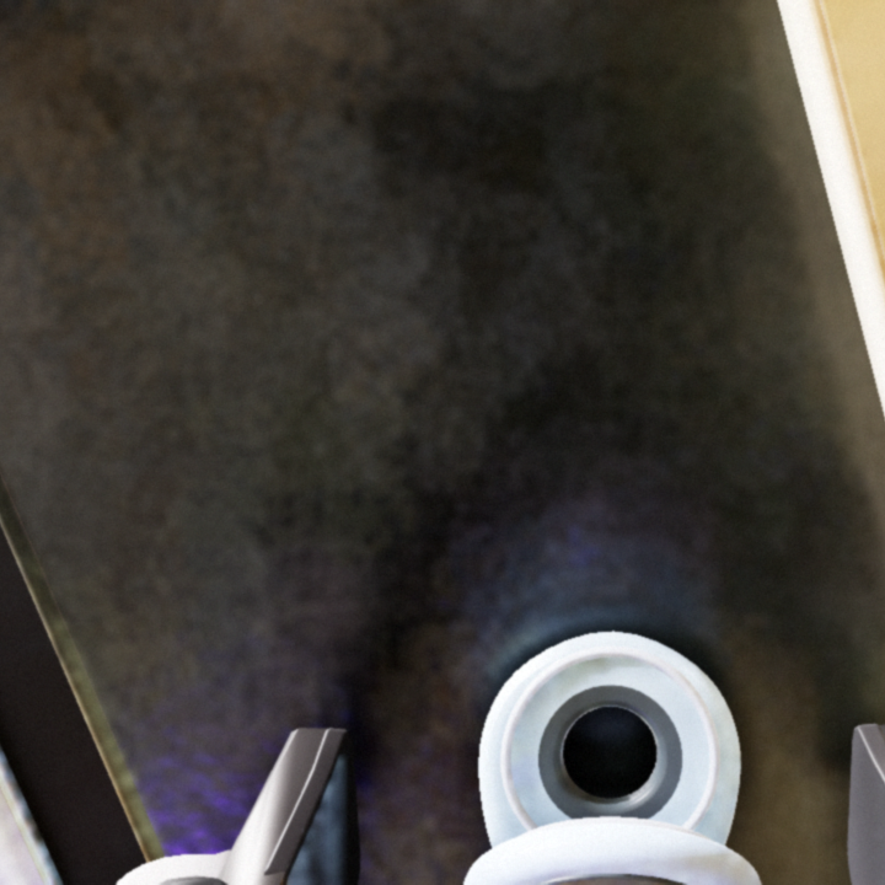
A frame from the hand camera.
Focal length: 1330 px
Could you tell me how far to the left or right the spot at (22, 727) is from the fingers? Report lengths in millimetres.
left by 80 millimetres
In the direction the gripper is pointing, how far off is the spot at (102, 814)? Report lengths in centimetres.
1.0 centimetres
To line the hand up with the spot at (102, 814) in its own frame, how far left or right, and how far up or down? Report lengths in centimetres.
left by 7.0 centimetres / down by 1.2 centimetres
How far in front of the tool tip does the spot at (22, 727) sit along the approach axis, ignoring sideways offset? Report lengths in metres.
0.010 metres
